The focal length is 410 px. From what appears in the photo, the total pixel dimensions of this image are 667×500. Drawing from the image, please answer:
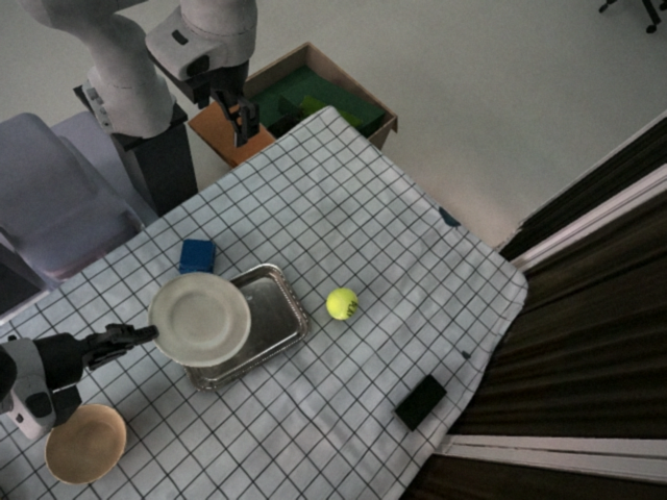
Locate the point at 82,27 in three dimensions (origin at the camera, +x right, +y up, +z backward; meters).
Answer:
(-0.415, 0.369, -0.675)

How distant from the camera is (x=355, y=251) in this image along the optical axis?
0.96 meters

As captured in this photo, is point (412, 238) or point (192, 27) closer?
point (192, 27)

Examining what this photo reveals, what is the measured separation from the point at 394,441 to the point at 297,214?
0.53m

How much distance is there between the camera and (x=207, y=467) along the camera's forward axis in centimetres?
72.4

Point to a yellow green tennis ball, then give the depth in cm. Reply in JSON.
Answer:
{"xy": [343, 298], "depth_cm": 84.2}

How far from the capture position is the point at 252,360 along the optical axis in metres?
0.81

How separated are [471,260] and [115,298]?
2.640 feet

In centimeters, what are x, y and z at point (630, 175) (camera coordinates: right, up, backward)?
(66.6, 16.7, -91.5)

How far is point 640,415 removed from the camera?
0.48 meters

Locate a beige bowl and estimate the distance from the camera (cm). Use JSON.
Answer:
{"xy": [106, 440], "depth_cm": 70.8}

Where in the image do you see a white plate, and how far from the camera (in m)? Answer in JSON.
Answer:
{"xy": [220, 315], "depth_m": 0.770}

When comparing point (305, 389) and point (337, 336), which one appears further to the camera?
point (337, 336)

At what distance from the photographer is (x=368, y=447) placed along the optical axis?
31.02 inches

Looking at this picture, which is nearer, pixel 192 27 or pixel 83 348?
pixel 192 27

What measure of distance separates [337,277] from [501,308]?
15.87 inches

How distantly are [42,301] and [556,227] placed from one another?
120.3 cm

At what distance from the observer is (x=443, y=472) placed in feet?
2.56

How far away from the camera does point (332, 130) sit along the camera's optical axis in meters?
1.09

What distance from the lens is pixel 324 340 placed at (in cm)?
85.9

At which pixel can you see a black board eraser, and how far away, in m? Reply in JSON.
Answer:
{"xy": [419, 410], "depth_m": 0.806}
